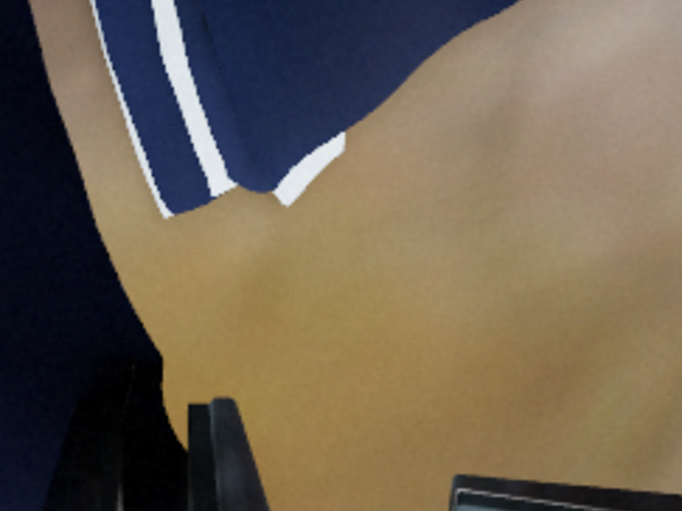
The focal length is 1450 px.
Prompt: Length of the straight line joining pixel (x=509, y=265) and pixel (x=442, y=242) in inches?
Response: 3.2 inches

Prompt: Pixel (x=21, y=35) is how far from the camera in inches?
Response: 6.7 inches

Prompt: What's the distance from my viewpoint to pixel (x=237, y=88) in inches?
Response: 26.2 inches

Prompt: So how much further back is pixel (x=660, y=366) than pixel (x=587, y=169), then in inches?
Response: 8.8 inches

